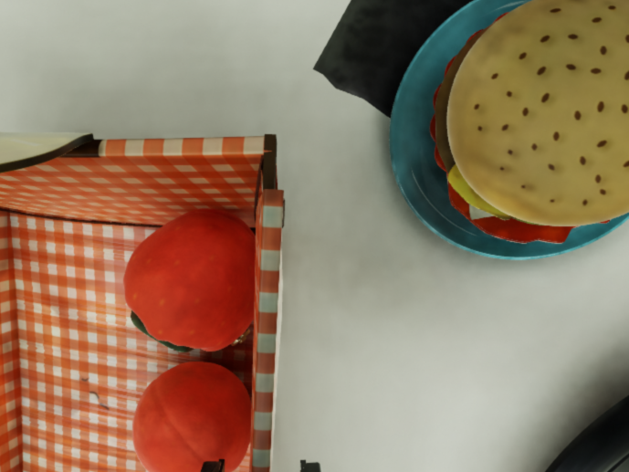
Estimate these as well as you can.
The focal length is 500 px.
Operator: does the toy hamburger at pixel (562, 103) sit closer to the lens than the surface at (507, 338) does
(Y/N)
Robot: Y
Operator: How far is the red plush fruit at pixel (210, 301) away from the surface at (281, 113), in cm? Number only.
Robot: 9.3
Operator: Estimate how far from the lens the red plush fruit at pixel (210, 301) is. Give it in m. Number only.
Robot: 0.164
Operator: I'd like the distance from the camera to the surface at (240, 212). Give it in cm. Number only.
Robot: 18.4
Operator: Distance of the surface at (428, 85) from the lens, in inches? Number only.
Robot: 8.0
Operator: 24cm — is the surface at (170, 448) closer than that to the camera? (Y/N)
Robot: Y
